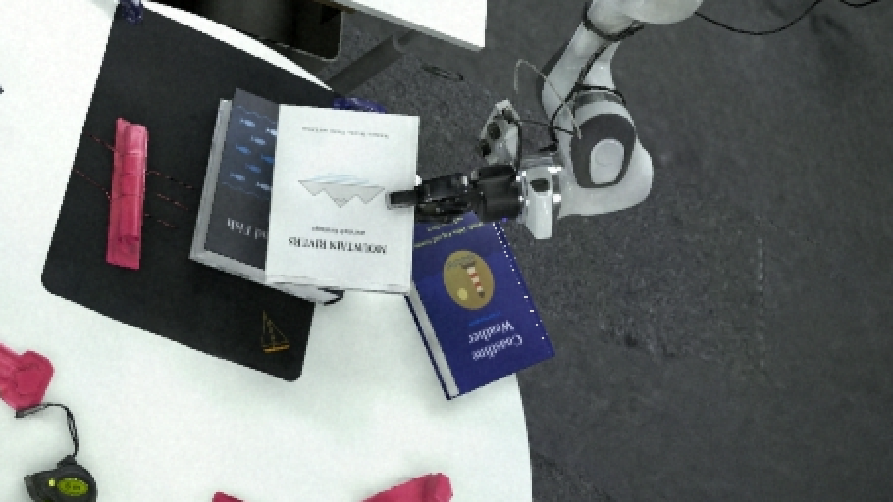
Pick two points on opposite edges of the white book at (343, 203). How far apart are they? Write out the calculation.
Physical span ≈ 23.9 cm
Opposite edges: (336, 289), (351, 109)
Span in pixels = √((351 - 336)² + (289 - 109)²) = 181 px
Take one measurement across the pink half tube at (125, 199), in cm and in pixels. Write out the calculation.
Physical span ≈ 19.7 cm
Opposite edges: (125, 120), (125, 266)
Span in pixels = 266 - 120 = 146 px
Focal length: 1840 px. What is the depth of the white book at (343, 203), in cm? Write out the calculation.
Distance = focal length · physical span / span in pixels = 1840 · 23.9 / 181 = 243.0 cm
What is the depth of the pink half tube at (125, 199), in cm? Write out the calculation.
Distance = focal length · physical span / span in pixels = 1840 · 19.7 / 146 = 248.3 cm
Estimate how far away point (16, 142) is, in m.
2.315
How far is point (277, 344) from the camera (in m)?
2.416
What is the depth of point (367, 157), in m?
2.381
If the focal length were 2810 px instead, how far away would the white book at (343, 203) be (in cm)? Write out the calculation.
Distance = focal length · physical span / span in pixels = 2810 · 23.9 / 181 = 371.0 cm
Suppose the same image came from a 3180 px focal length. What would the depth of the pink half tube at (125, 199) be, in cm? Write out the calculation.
Distance = focal length · physical span / span in pixels = 3180 · 19.7 / 146 = 429.1 cm
